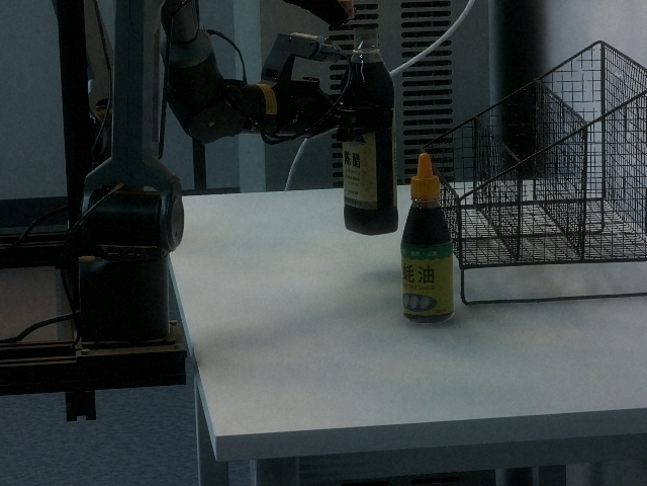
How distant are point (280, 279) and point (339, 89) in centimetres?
76.5

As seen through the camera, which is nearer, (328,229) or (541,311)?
(541,311)

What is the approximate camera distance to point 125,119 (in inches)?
101.92

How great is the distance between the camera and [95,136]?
3146mm

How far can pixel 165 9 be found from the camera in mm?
2726

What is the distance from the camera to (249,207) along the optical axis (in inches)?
134.96

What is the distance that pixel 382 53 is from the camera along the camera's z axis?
12.069 ft

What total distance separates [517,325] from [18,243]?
2.406 ft

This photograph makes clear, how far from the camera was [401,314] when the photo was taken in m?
2.790

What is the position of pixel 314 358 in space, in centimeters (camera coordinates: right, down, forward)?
(-0.9, 11.8, 261.1)

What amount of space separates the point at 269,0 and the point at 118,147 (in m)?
1.091

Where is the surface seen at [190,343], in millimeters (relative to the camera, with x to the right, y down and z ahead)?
(-141, 107, 2722)

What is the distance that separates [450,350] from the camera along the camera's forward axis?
262.5 cm

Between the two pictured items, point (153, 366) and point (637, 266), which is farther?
point (637, 266)

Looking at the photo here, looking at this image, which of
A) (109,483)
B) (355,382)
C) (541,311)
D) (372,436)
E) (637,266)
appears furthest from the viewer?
(109,483)

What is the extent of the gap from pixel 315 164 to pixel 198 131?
2.885 ft

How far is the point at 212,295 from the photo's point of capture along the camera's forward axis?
2.914 m

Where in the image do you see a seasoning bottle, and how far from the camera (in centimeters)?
(423,260), 272.1 centimeters

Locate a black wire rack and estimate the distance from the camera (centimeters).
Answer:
[531, 262], 281.4 centimeters
